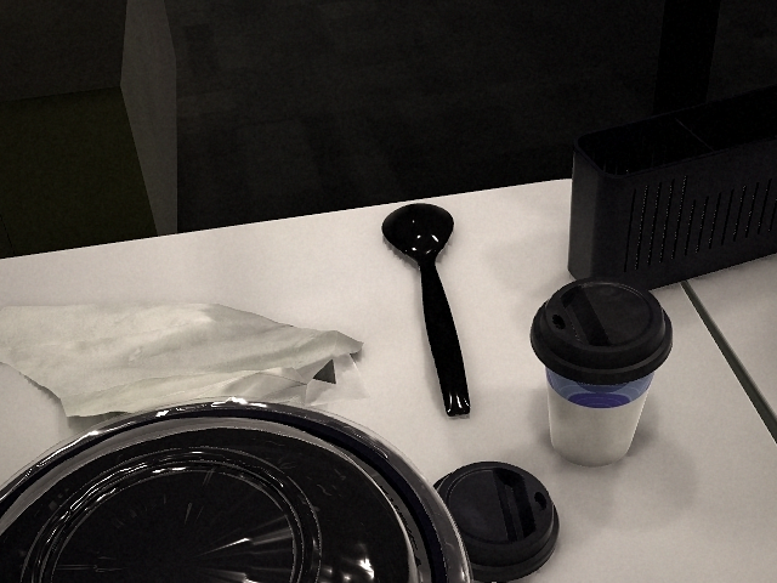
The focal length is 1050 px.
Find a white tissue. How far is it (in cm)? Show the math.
Position in the image: (61, 343)
Endpoints: (10, 364), (354, 352)
Size in the image = sqrt((354 - 10)^2 + (364 - 352)^2) = 344 px
Actual size: about 25.2 cm
Distance from the camera = focal length * actual size / size in the image = 1050 * 25.2 / 344 = 76.9 cm
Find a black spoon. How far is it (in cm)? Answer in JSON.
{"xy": [407, 226], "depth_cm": 83.2}
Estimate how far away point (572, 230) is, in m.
0.77
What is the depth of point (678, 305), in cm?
76.3
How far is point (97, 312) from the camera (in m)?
0.78
